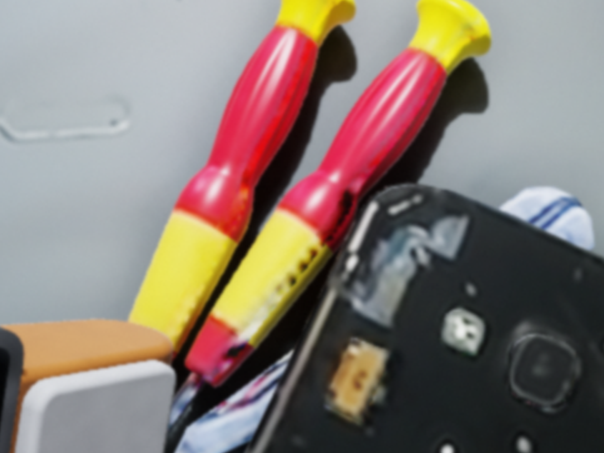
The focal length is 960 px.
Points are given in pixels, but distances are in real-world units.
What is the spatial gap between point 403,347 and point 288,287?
2.2 cm

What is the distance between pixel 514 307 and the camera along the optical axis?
16.6cm

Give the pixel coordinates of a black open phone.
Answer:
[589, 413]

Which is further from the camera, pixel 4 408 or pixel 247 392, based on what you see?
pixel 247 392

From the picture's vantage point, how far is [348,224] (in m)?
0.172

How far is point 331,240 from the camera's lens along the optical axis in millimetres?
170

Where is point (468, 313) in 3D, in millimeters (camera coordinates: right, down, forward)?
(29, 15, 166)

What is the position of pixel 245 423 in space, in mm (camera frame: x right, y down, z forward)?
(-10, 35, 171)

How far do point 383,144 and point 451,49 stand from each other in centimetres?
2.3

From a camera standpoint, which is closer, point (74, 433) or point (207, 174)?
point (74, 433)

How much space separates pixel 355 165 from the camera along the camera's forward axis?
0.172 m

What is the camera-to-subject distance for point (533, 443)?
0.162 m

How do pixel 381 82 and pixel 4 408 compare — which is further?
pixel 381 82

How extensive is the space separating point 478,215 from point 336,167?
0.087 ft

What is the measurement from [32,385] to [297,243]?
0.063m

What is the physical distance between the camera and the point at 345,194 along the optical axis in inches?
6.74

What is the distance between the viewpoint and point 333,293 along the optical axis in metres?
0.166

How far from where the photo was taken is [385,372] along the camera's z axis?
0.164m
